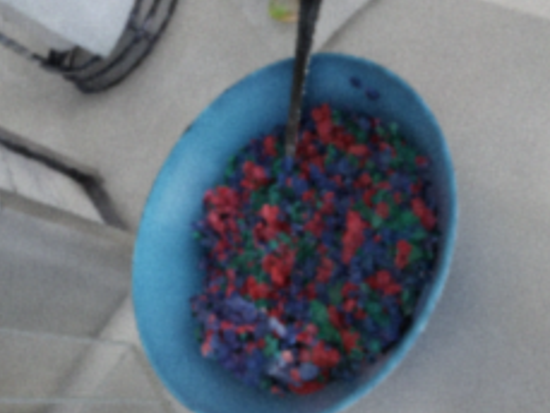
Q: Which is farther away in this picture, point (238, 15) or point (469, 3)?
A: That would be point (238, 15).
Q: The blue bowl @ (234, 116): less than 40 cm from camera?
A: yep
Q: What is the true 3D distance from the blue bowl @ (234, 116) to point (231, 382)?
A: It's about 14.4 cm.
Q: Am I right that point (243, 111) is closer to the camera than point (404, 399), or not?
A: nope
Q: What depth would a depth sensor at the camera report for point (522, 349)?
A: I'd estimate 19.3 cm.
Q: Between point (231, 382) and point (94, 315), which is further from where the shot was taken?
A: Point (94, 315) lies farther out.
Q: Find the distance between point (243, 111) and point (94, 315).
A: Best guess: 19.3 cm.
